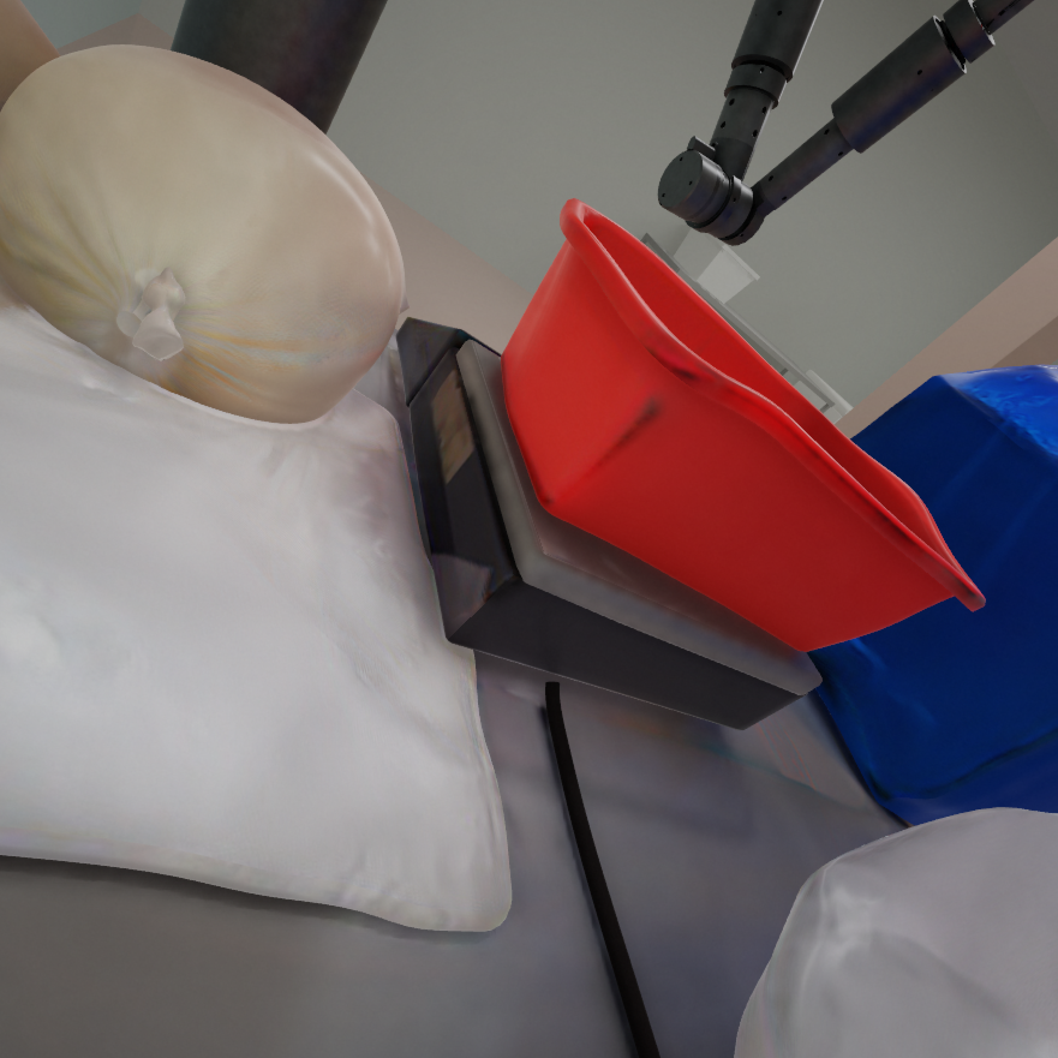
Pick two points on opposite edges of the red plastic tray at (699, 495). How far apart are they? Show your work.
Actual span ~ 26.5 cm
Edge pixels: (524, 312), (872, 631)
Apparent span = sqrt((872 - 524)**2 + (631 - 312)**2) = 472 px
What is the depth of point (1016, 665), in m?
0.469
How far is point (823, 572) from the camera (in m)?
0.328
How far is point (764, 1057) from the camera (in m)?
0.148
